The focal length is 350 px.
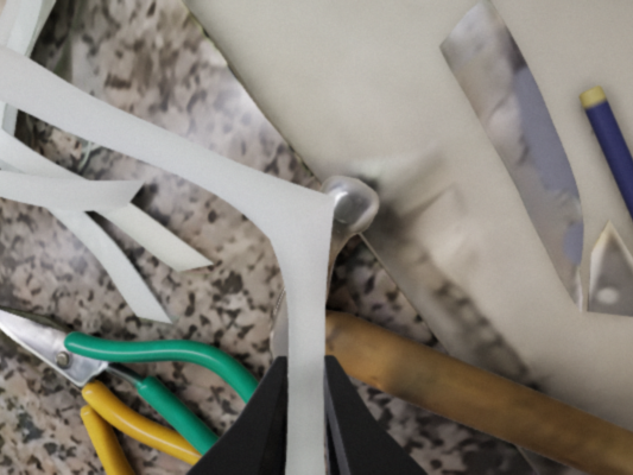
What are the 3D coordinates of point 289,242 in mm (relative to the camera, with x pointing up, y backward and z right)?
(-2, -115, -9)

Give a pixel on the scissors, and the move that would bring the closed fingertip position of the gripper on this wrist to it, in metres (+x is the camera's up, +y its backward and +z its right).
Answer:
[74, 365], offset (-0.030, -0.084, -0.130)

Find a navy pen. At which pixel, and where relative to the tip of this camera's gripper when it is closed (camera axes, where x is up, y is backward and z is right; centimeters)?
(600,111), offset (9.2, -4.1, 12.0)

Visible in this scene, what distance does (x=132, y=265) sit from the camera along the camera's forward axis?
183 mm

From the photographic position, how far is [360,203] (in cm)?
14.0

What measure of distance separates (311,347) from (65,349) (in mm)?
158

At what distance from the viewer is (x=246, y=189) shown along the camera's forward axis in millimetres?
114

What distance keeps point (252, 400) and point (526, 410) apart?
0.120 meters

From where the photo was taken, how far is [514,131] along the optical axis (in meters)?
0.158

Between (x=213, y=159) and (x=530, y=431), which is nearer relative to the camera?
(x=213, y=159)

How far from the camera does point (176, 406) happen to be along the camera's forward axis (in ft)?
0.594

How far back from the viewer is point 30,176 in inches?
6.51

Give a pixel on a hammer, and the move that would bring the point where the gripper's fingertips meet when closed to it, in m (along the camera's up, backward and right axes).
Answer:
[431, 382], offset (-0.019, -0.038, 0.050)

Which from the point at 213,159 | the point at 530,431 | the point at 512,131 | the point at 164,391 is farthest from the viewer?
the point at 164,391

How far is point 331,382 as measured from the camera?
3.30 inches

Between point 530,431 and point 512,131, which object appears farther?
point 512,131

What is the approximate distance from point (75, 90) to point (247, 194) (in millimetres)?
62

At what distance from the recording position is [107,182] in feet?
0.558

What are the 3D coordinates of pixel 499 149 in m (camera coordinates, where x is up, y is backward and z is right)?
(0.040, -0.160, 0.083)

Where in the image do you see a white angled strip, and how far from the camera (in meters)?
[310, 215], 0.116 meters
